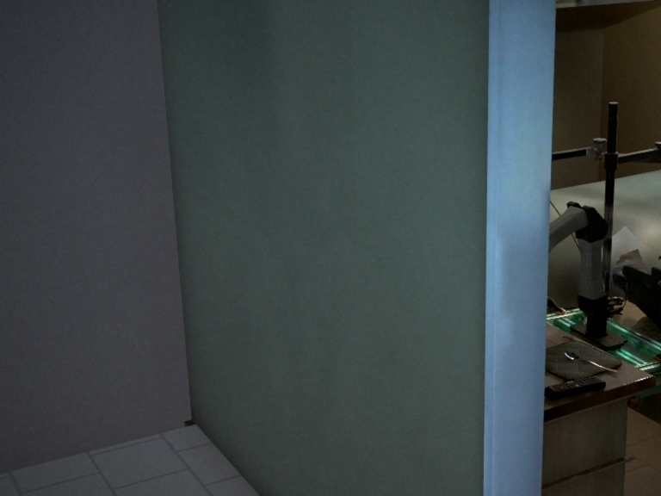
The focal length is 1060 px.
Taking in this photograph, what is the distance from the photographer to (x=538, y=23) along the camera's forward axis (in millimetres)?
2243

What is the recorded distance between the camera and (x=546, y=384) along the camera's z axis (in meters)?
2.896

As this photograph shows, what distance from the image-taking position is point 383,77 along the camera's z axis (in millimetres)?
2700

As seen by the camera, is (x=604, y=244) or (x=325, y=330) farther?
(x=604, y=244)

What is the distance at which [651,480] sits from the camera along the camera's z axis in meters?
4.103

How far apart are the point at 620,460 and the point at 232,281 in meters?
1.594

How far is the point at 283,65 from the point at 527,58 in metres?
1.138

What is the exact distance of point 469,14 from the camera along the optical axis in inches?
91.21

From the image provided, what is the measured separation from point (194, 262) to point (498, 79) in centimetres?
232.8

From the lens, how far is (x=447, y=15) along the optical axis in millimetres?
2395

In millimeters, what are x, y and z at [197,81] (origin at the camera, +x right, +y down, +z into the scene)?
(-493, -618, 3940)

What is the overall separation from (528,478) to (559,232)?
0.867 metres

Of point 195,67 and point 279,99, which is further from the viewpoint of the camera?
point 195,67

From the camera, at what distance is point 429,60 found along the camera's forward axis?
8.172 ft

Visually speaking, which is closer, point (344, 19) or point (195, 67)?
point (344, 19)

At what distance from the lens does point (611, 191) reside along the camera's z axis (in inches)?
139.23

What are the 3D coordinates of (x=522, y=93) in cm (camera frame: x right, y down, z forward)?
(40.9, -33.0, 226.9)
